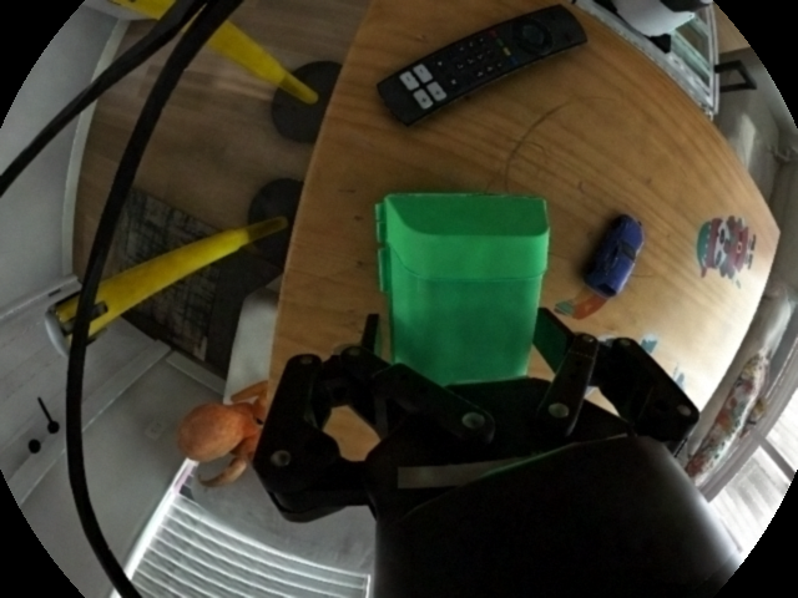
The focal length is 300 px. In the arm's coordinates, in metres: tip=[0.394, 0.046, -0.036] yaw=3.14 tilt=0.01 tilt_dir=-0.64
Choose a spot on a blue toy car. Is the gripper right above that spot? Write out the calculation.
Blue toy car: at (605, 280)
Going straight down, the gripper lands at: (446, 291)
Error right in the image ≈ 0.121 m
Error up in the image ≈ 0.013 m
Image right, in the arm's axes = (cos(yaw), sin(yaw)) = (cos(3.14), sin(3.14)) = (-1.000, 0.002)
Image up, in the arm's axes = (-sin(yaw), cos(yaw)) = (-0.002, -1.000)
Move = error right × image right + error up × image up = 0.121 × (-1.000, 0.002) + 0.013 × (-0.002, -1.000) = (-0.121, -0.013) m
New position = tip + move = (0.394, 0.046) + (-0.121, -0.013) = (0.273, 0.033) m
Distance to move = √((-0.121)² + (-0.013)²) = 0.122 m
Lined up (within 0.02 m)? 0.122 ≥ 0.02, so no
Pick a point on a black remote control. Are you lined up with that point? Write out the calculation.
Black remote control: at (439, 77)
Going straight down, the gripper lands at: (446, 291)
Error right in the image ≈ -0.004 m
Error up in the image ≈ 0.146 m
Image right, in the arm's axes = (cos(yaw), sin(yaw)) = (cos(3.14), sin(3.14)) = (-1.000, 0.002)
Image up, in the arm's axes = (-sin(yaw), cos(yaw)) = (-0.002, -1.000)
Move = error right × image right + error up × image up = -0.004 × (-1.000, 0.002) + 0.146 × (-0.002, -1.000) = (0.004, -0.146) m
New position = tip + move = (0.394, 0.046) + (0.004, -0.146) = (0.398, -0.100) m
Distance to move = √(0.004² + (-0.146)²) = 0.146 m
Lined up (within 0.02 m)? 0.146 ≥ 0.02, so no
